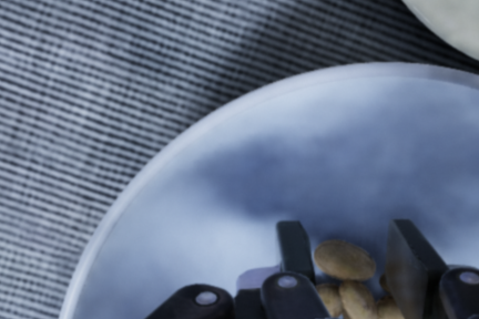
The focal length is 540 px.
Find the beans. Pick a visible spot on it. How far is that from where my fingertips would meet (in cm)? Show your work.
Where the fingertips would meet: pixel (341, 247), depth ~ 16.9 cm
Beans: pixel (346, 265), depth ~ 18.0 cm
Ahead = object depth - fingertip depth = 18.0 - 16.9 = 1.1 cm
Right of the fingertips ~ 0.3 cm
Down from the fingertips ~ 0.7 cm
Total distance = sqrt(ahead**2 + right**2 + down**2) = sqrt(1.1**2 + 0.3**2 + 0.7**2) = 1.3 cm
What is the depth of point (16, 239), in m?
0.186
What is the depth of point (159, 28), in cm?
18.4
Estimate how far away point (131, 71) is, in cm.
18.4
